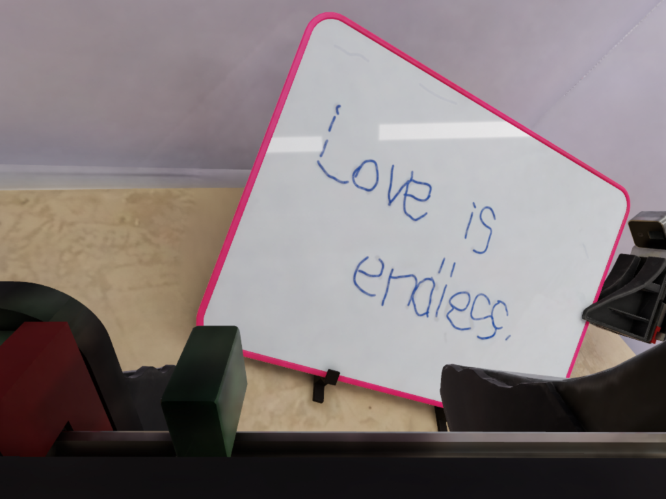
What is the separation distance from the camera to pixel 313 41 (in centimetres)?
33.8

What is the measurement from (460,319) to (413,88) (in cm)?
23.0

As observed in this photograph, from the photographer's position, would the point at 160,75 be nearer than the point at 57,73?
No

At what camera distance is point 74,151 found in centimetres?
41.0

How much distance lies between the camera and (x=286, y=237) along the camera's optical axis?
0.348 m

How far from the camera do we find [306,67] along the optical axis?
339 mm

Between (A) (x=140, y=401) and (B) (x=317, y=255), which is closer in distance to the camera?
(A) (x=140, y=401)

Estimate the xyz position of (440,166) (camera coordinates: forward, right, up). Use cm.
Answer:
(39.0, 10.3, 8.0)

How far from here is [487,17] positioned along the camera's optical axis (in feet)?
1.828

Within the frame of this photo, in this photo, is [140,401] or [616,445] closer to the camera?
[616,445]

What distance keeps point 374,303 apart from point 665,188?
74.9 cm

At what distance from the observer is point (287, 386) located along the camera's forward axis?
1.235 ft

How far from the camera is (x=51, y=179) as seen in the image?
40.1 cm

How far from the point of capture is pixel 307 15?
0.416 meters

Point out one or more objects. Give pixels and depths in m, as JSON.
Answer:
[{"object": "white board", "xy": [386, 286], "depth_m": 0.384}, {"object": "black easel stand", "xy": [318, 383], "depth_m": 0.387}]

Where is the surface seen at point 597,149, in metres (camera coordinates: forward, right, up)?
(0.862, 0.559, 0.211)

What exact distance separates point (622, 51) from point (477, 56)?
421mm

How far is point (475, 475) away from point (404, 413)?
448 millimetres
